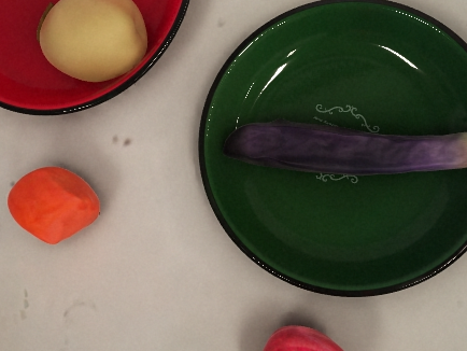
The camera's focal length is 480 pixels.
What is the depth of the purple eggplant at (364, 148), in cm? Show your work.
True size: about 3.3 cm
Edge pixels: (363, 175), (366, 132)
Size in pixels = sqrt((366 - 363)^2 + (175 - 132)^2) = 43 px
Distance from the camera = focal length * true size / size in pixels = 480 * 3.3 / 43 = 36.8 cm
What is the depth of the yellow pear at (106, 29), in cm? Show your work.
True size: about 8.8 cm
Edge pixels: (45, 56), (141, 14)
Size in pixels = sqrt((141 - 45)^2 + (56 - 14)^2) = 105 px
Distance from the camera = focal length * true size / size in pixels = 480 * 8.8 / 105 = 40.2 cm
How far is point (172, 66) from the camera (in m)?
0.42
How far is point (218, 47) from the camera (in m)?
0.42
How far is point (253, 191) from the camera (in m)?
0.39
